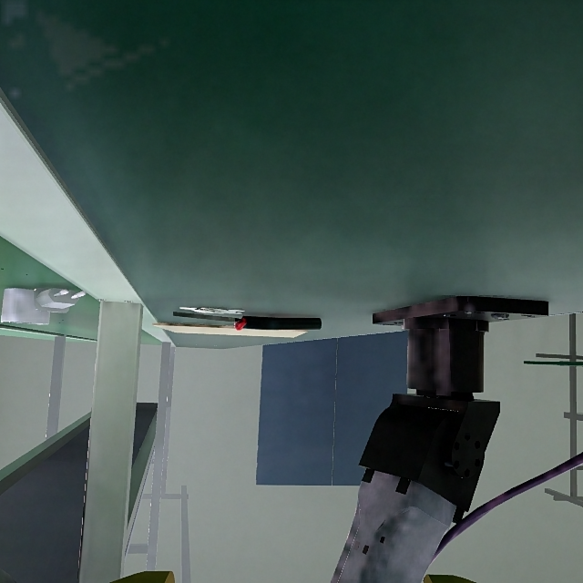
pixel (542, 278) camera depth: 31.7 cm
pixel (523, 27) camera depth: 8.5 cm
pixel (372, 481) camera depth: 46.9 cm
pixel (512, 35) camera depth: 8.7 cm
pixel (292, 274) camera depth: 34.7 cm
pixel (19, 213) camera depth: 20.8 cm
